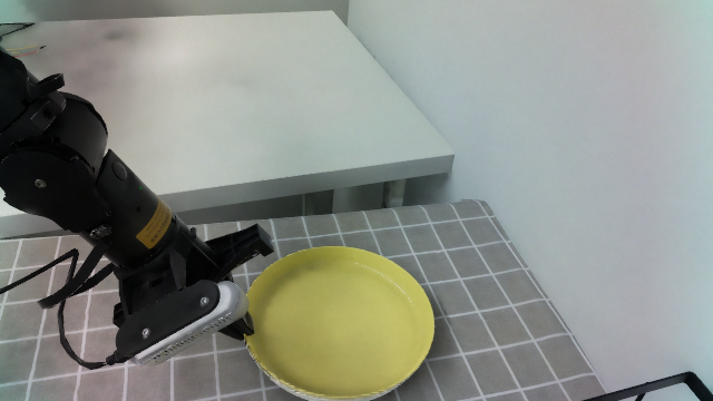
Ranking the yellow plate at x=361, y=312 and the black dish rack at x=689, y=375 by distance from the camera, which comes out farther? the yellow plate
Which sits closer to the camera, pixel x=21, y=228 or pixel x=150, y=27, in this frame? pixel x=21, y=228
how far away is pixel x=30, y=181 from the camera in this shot 34.2cm
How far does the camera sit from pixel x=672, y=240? 44.1cm
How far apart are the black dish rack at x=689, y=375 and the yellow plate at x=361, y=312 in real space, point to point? 28.3cm
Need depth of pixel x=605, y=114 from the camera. 50.6cm
